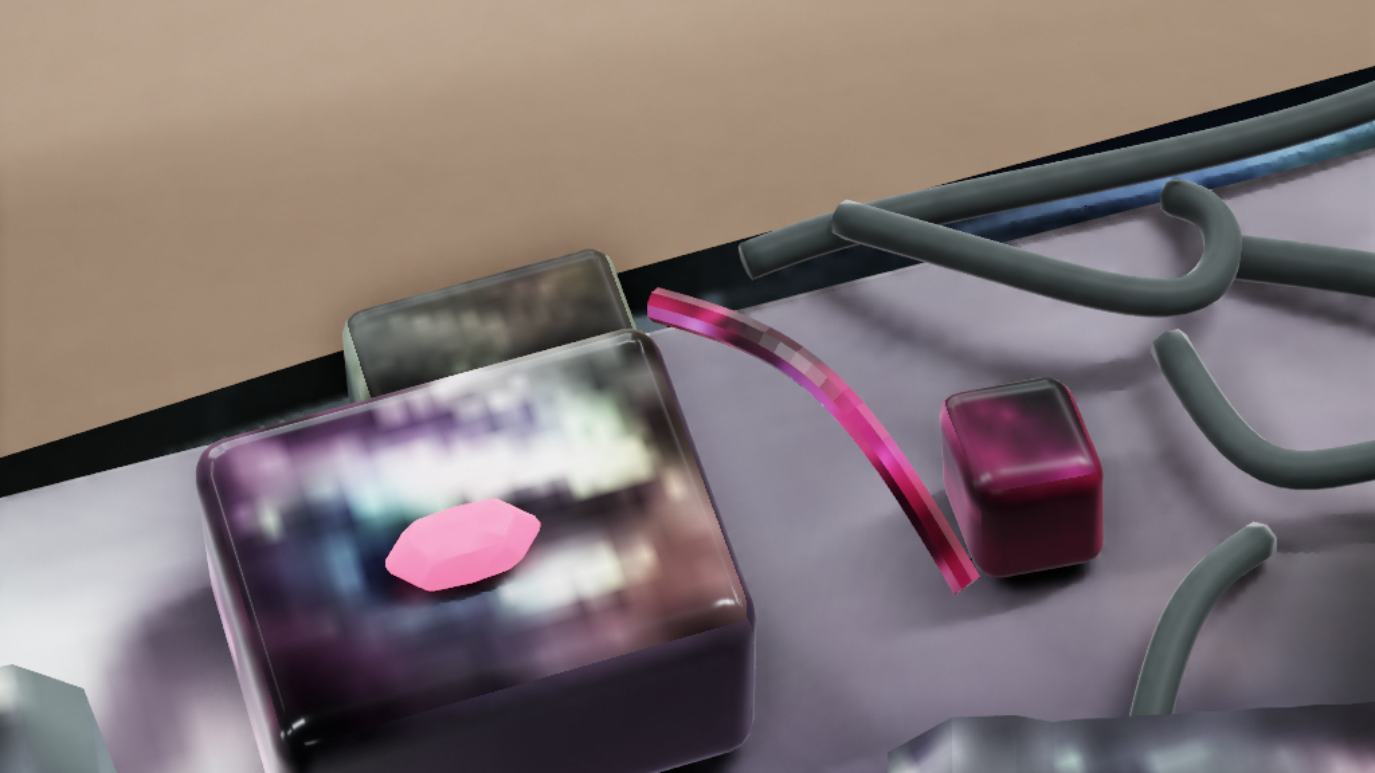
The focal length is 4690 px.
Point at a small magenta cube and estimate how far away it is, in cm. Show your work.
Pixel: (1018, 510)
Endpoints: (1006, 383), (1040, 570)
Apparent size = sqrt((1040 - 1006)**2 + (570 - 383)**2) = 190 px
Real size ~ 2.1 cm
Distance = focal length * real size / apparent size = 4690 * 2.1 / 190 = 51.8 cm
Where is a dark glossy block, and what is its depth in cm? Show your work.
Pixel: (595, 573)
Endpoints: (223, 623), (708, 484)
Apparent size = sqrt((708 - 223)**2 + (623 - 484)**2) = 505 px
Real size ~ 5.2 cm
Distance = focal length * real size / apparent size = 4690 * 5.2 / 505 = 48.3 cm
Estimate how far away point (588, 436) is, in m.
0.485
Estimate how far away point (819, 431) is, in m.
0.518
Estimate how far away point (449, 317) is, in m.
0.507
